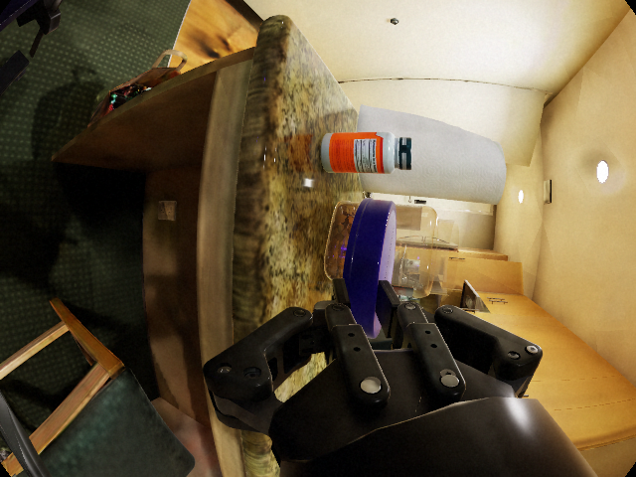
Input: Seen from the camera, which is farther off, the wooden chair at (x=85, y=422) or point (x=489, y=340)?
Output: The wooden chair at (x=85, y=422).
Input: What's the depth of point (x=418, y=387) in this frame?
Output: 7.3 cm.
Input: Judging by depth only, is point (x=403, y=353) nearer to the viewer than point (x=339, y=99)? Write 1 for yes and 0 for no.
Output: 1
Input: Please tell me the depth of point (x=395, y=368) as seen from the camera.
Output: 8.4 cm.
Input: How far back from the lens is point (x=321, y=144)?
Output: 30.1 cm.
